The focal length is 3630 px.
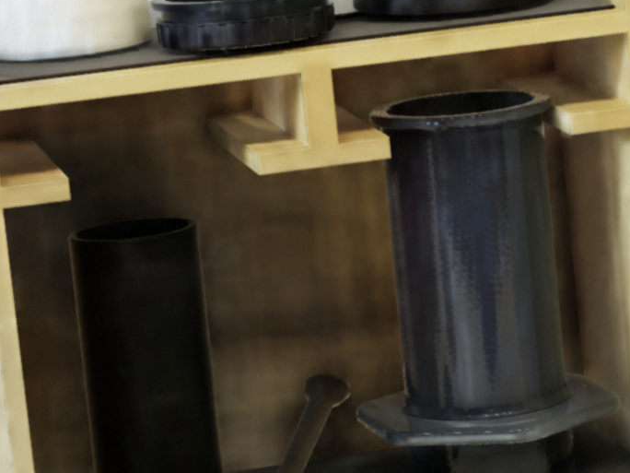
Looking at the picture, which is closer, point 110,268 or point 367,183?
point 110,268

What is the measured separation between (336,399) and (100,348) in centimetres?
10.9

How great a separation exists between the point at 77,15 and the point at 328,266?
0.561ft

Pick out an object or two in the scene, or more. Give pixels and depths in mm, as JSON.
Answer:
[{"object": "black lid", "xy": [185, 14], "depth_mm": 1330}]

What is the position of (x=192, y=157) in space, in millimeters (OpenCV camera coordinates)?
(-48, -31, 1440)

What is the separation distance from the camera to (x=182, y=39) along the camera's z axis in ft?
4.367

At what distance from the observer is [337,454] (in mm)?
1468

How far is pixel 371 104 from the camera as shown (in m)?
1.451

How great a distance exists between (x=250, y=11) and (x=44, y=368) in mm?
197

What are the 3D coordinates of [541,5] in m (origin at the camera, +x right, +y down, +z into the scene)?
(0.086, -0.087, 1.377)

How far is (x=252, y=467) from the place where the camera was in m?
1.462

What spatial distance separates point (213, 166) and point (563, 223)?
0.146 m

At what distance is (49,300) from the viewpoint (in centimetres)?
143.6

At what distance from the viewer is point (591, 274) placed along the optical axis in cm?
145.0

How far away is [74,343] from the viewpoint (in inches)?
56.71

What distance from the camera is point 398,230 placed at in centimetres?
137.8
